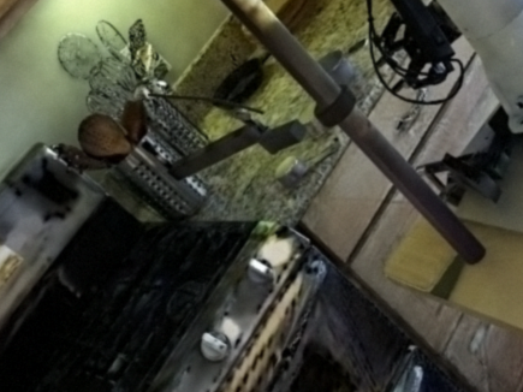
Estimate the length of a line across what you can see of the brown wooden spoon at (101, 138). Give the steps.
Actual size ≈ 9.8 cm
Edge pixels: (89, 115), (113, 159)
Size in the image = sqrt((113 - 89)^2 + (159 - 115)^2) = 50 px
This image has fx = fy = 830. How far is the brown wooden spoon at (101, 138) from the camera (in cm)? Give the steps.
Depth = focal length * actual size / size in the image = 830 * 9.8 / 50 = 162.7 cm
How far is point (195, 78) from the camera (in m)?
2.034
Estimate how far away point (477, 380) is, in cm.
175.8
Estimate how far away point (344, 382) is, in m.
1.449
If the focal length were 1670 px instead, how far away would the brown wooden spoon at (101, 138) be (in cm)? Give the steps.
Depth = focal length * actual size / size in the image = 1670 * 9.8 / 50 = 327.3 cm
